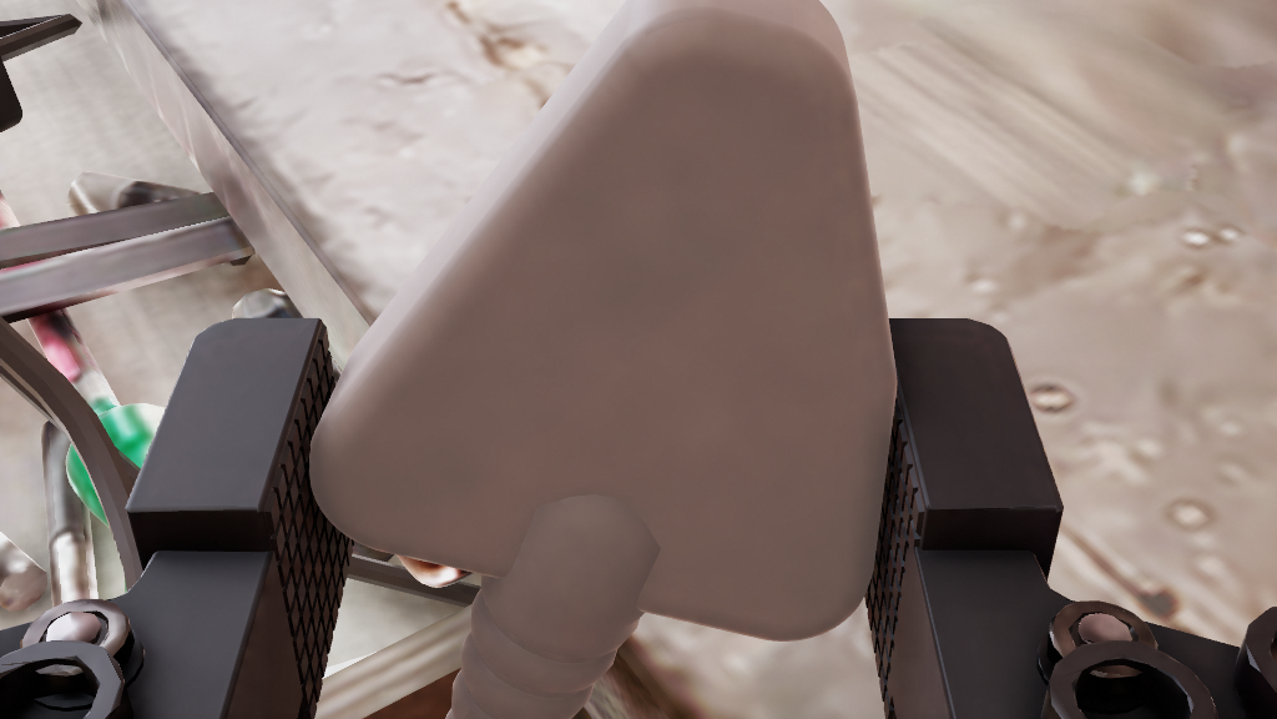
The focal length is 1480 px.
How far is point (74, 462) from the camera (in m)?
0.28
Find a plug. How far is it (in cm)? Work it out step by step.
Pixel: (607, 326)
Endpoints: (329, 398), (889, 317)
Apparent span = √((889 − 329)² + (398 − 317)²) = 566 px
True span ≈ 3.3 cm
Distance = focal length × true span ÷ apparent span = 1480 × 3.3 ÷ 566 = 8.6 cm
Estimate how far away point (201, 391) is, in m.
0.09
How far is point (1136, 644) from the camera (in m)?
0.07
